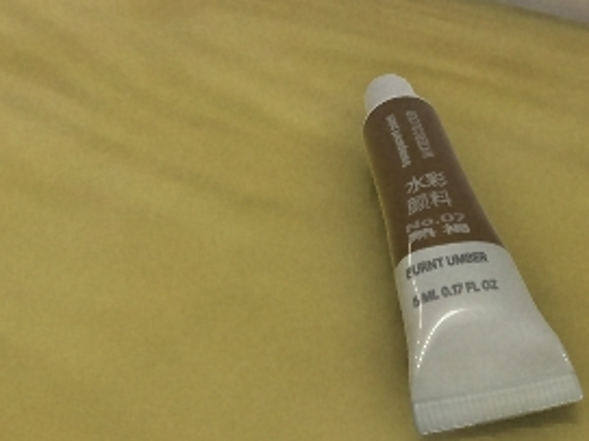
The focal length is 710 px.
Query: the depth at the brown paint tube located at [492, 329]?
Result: 75 mm
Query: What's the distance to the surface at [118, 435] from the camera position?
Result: 77 mm
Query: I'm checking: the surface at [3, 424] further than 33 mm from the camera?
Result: yes
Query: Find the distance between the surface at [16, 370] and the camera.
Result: 84 mm
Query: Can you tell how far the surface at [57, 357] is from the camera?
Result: 85 mm
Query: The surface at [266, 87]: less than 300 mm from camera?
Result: yes
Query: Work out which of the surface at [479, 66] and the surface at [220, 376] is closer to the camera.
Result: the surface at [220, 376]
